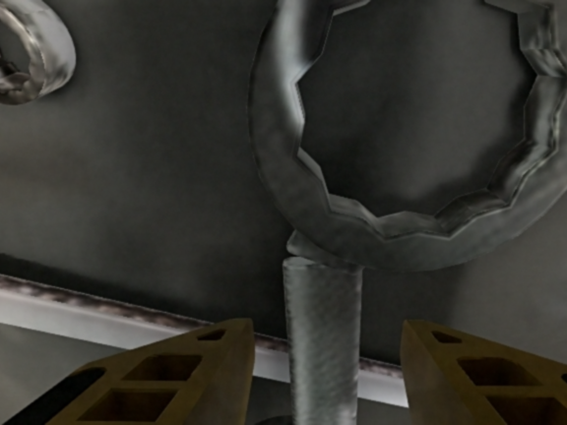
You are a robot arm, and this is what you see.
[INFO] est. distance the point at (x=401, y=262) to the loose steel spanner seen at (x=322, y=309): 3.3 centimeters
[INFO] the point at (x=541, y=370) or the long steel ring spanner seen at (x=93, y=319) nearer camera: the point at (x=541, y=370)
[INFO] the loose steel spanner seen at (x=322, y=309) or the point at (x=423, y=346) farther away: the loose steel spanner seen at (x=322, y=309)
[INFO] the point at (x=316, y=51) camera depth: 6.2 centimeters
